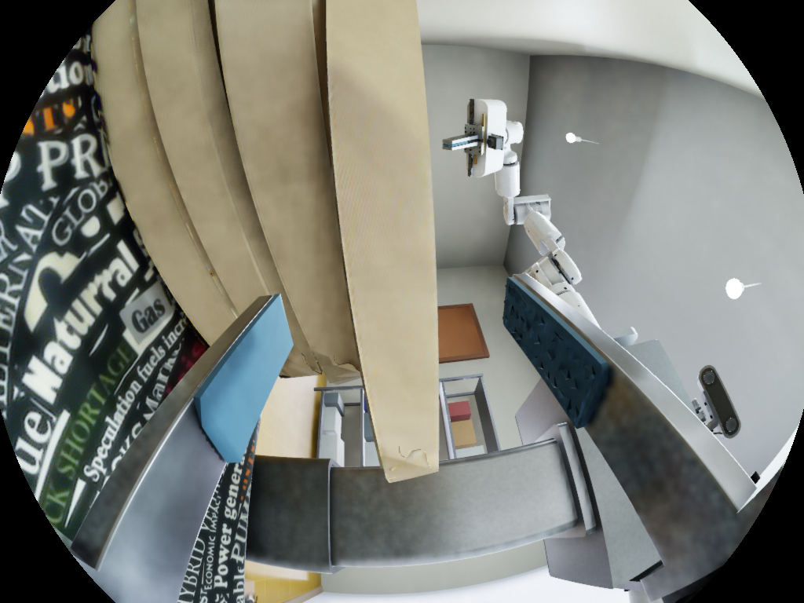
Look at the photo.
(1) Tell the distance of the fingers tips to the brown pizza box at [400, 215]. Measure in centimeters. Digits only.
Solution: 4.4
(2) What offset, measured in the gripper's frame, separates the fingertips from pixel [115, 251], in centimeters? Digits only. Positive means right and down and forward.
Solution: (-16.2, -2.5, 3.1)
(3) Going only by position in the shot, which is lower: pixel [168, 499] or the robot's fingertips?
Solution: pixel [168, 499]
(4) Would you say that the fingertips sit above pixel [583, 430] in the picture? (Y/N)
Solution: Y
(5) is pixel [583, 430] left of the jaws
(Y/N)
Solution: N
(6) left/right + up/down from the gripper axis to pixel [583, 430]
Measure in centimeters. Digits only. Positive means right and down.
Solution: (22.0, 20.3)
